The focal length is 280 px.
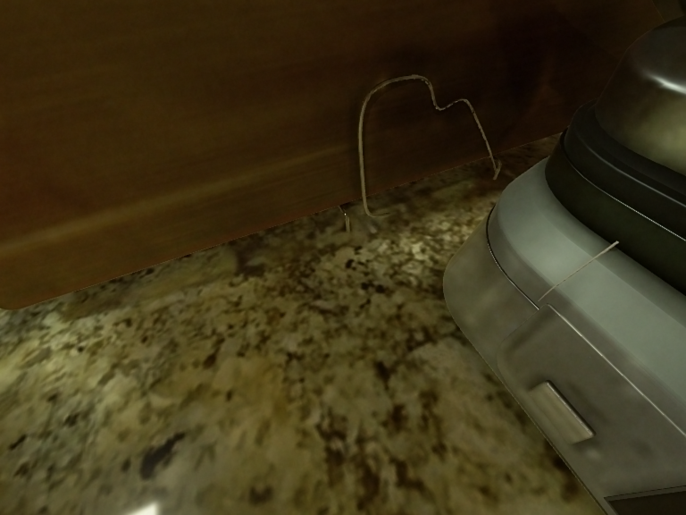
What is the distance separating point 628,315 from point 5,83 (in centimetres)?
22.8

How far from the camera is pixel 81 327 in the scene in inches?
7.13

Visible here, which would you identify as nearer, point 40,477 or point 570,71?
point 40,477

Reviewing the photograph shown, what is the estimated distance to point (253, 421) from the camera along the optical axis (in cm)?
14.2

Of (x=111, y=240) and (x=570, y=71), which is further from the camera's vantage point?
(x=570, y=71)

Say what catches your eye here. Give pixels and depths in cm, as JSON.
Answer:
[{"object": "curved wire", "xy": [390, 80], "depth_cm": 15.2}]

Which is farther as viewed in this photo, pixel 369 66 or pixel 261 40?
pixel 369 66

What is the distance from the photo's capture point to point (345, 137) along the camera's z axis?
0.174m

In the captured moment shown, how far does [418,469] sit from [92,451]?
157 mm

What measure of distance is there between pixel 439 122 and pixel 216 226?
0.545 ft

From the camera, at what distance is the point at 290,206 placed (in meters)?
0.195

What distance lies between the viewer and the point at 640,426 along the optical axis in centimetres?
8.6

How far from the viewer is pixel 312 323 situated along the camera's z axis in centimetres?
17.5

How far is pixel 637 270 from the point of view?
0.295 feet

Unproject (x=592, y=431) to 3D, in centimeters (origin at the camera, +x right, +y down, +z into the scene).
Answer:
(8.5, 5.9, 9.6)

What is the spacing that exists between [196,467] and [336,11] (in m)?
0.219

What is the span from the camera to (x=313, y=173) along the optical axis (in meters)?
0.183

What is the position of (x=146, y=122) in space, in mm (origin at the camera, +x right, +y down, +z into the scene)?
(-89, -61, 128)
